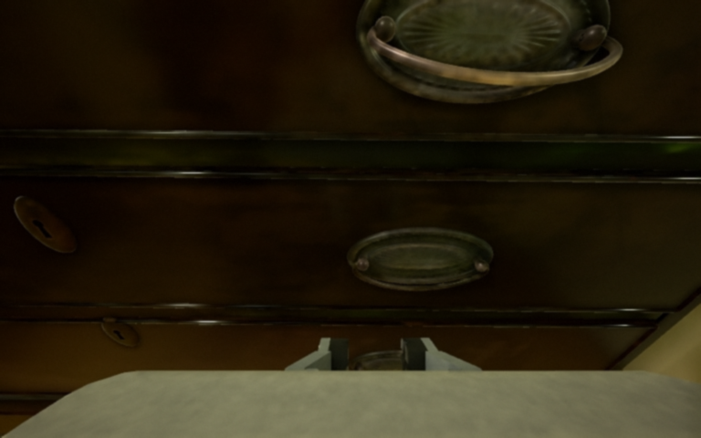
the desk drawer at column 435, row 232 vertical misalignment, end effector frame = Up by 2.5 in
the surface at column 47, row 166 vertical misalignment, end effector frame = Up by 4.0 in
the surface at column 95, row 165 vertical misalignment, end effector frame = Up by 4.1 in
